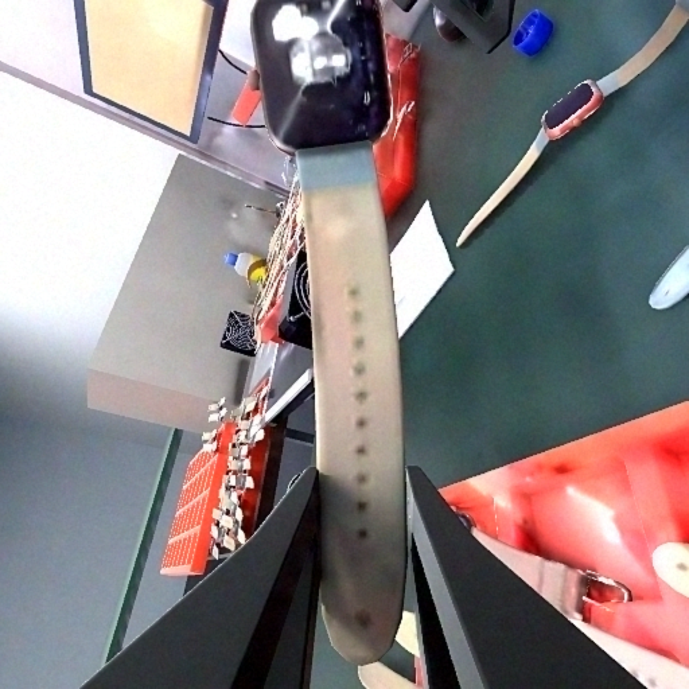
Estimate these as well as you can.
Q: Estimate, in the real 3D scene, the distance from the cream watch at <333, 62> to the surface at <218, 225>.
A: About 168.9 centimetres
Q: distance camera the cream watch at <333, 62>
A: About 11.7 centimetres
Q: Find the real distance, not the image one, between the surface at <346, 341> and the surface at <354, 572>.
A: About 5.3 centimetres
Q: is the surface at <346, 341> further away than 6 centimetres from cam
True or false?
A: True
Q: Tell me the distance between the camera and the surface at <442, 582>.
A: About 6.4 centimetres
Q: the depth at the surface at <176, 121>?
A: About 111.0 centimetres
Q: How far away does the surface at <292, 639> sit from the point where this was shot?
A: About 8.7 centimetres
